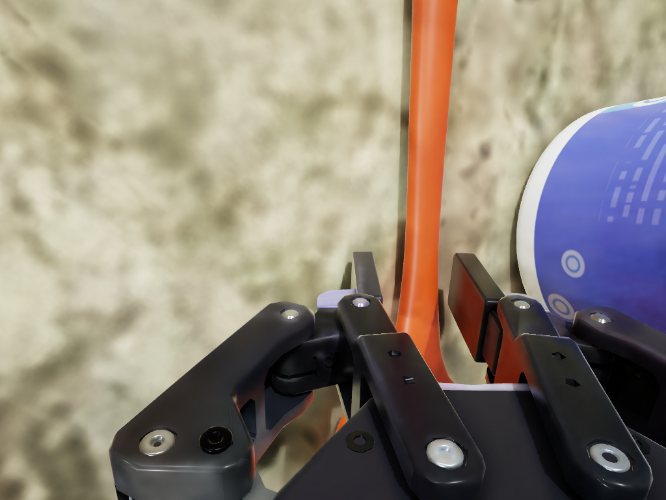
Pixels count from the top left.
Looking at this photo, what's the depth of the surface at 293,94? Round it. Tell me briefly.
Somewhere near 0.16 m.
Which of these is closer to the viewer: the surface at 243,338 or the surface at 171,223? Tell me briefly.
Pretty sure it's the surface at 243,338.
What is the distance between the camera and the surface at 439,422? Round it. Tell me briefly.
It's about 0.08 m away.
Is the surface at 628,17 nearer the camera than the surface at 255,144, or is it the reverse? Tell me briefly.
the surface at 255,144
